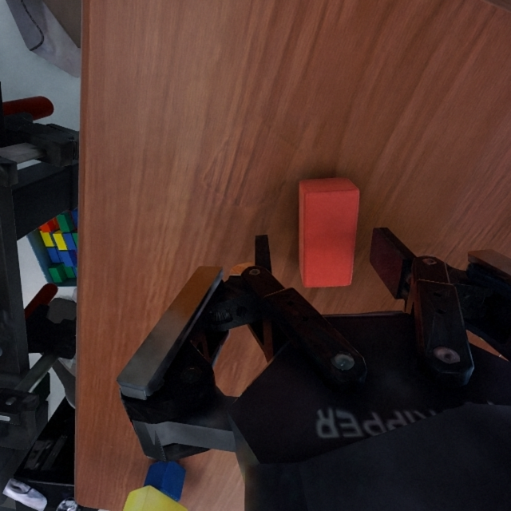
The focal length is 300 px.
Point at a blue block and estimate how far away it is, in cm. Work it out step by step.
Location: (169, 485)
Edges: (148, 469), (183, 485)
Apparent span = sqrt((183 - 148)^2 + (485 - 469)^2) = 38 px
True span: about 4.2 cm
Depth = focal length * true span / apparent span = 300 * 4.2 / 38 = 33.2 cm
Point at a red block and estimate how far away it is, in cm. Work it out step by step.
Location: (318, 219)
Edges: (329, 178), (329, 286)
Apparent span = 286 - 178 = 108 px
True span: about 6.4 cm
Depth = focal length * true span / apparent span = 300 * 6.4 / 108 = 17.8 cm
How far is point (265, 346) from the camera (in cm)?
11.4
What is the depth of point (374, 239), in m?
0.16
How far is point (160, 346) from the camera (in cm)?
8.4
